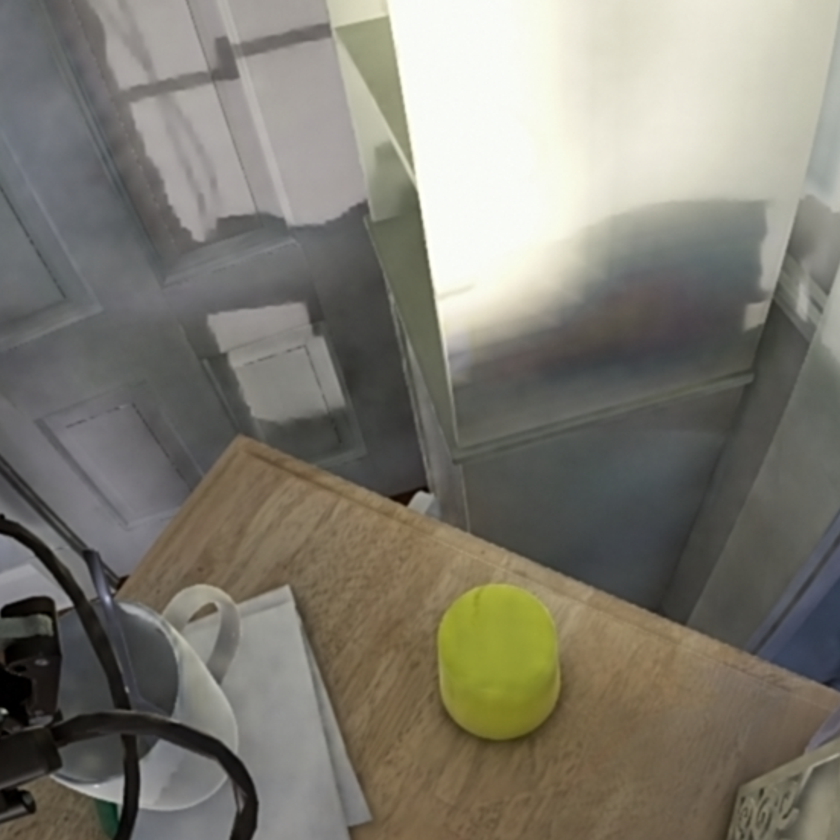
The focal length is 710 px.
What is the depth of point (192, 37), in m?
0.708
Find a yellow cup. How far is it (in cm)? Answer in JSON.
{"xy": [489, 626], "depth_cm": 35.4}
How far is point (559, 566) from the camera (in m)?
0.844
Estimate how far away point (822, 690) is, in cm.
38.7
